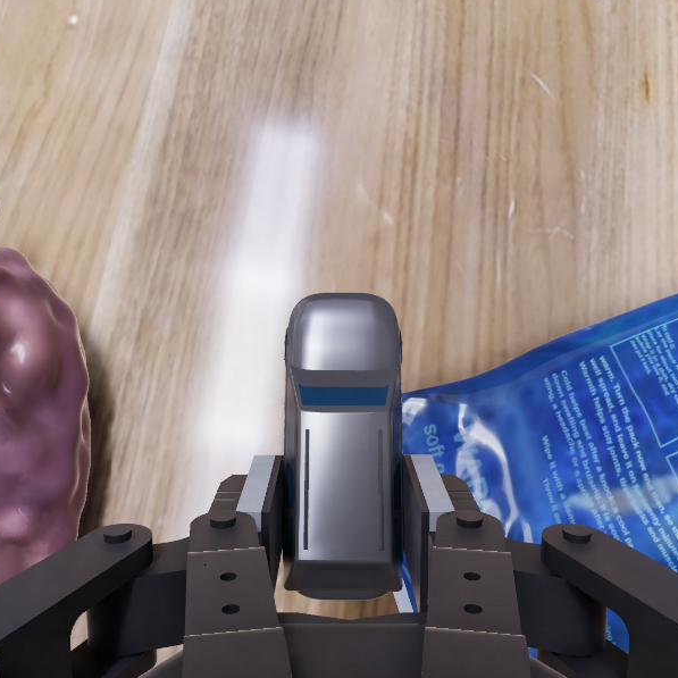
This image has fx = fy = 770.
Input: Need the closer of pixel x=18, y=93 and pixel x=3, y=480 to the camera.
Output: Pixel x=3, y=480
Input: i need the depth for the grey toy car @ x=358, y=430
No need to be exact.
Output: Approximately 18 cm
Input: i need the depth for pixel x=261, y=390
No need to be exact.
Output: Approximately 31 cm
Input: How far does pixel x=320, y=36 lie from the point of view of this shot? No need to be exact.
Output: Approximately 36 cm
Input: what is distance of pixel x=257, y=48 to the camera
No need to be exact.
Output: Approximately 36 cm
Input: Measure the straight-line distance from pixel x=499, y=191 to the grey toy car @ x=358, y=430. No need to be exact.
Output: Approximately 19 cm
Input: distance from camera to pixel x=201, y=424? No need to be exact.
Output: Approximately 31 cm
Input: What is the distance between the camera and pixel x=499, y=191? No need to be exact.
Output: Approximately 34 cm
